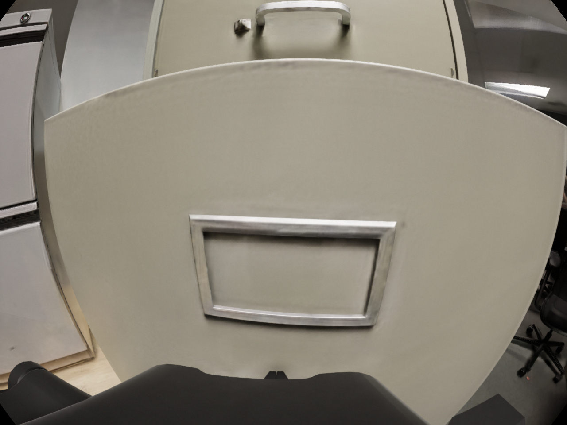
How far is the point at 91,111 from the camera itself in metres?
0.091

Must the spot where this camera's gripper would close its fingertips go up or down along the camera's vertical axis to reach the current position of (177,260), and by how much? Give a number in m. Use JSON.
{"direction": "up", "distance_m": 0.076}

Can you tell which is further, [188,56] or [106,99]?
[188,56]

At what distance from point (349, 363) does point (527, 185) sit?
0.459ft

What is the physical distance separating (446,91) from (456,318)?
11.7cm

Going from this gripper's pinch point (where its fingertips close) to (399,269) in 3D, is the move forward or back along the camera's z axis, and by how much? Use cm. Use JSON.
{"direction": "back", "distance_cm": 2.4}

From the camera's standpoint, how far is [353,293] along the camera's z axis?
0.326 ft

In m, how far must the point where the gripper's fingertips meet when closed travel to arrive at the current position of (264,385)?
0.117

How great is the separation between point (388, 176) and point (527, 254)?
111 mm

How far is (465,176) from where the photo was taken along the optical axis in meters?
0.080

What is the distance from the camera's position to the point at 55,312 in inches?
9.89

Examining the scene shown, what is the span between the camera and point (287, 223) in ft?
0.301

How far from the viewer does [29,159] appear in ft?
0.667

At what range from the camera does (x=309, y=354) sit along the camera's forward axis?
0.112 meters

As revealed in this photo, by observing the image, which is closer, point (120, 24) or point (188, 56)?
point (188, 56)

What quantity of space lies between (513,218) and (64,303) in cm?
56.6

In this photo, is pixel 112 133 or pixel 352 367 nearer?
pixel 112 133

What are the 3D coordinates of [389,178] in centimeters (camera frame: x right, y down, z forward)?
(4.1, -1.3, 8.5)

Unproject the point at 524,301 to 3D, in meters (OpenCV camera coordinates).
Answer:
(0.163, 0.061, 0.091)

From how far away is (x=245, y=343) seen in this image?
0.377 ft

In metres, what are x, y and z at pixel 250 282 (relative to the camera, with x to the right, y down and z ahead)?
(-0.015, 0.032, 0.104)

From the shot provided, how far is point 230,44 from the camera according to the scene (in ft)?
0.660

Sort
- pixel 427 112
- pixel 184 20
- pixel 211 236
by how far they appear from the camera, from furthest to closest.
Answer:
pixel 184 20 → pixel 211 236 → pixel 427 112

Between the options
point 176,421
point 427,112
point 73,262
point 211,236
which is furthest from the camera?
point 73,262

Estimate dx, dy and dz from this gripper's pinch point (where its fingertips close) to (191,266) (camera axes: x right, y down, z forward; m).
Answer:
(-0.040, -0.074, -0.013)

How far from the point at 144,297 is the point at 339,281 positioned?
0.359 feet

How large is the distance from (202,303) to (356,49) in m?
0.252
